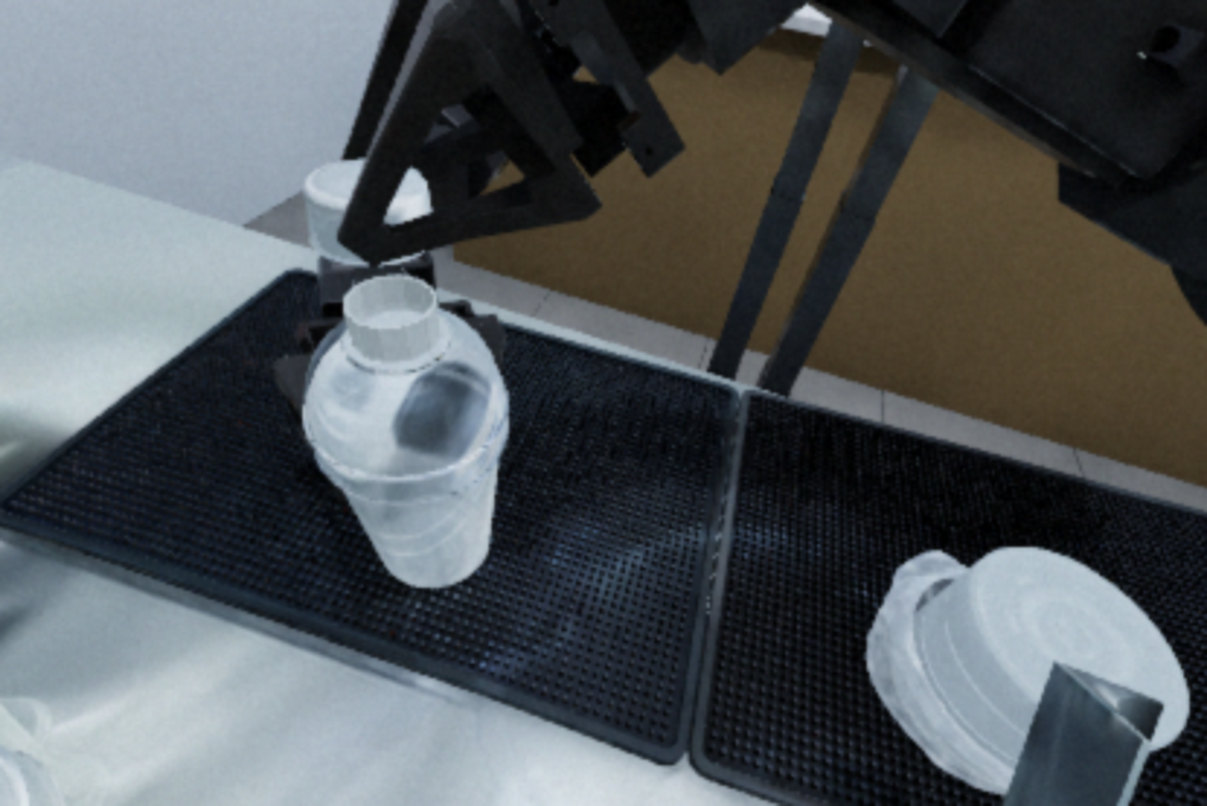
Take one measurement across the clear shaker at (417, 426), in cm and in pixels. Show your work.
Physical size ≈ 8.7 cm
Edge pixels: (334, 482), (499, 372)
Apparent size = √((499 - 334)² + (482 - 372)²) = 198 px
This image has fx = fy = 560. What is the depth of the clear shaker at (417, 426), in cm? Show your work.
Distance = focal length × physical size / apparent size = 560 × 8.7 / 198 = 24.6 cm
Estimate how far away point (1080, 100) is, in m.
0.196
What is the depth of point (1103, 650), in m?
0.273
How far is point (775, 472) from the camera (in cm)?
45.2
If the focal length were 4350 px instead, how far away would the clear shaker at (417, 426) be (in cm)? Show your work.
Distance = focal length × physical size / apparent size = 4350 × 8.7 / 198 = 191.1 cm
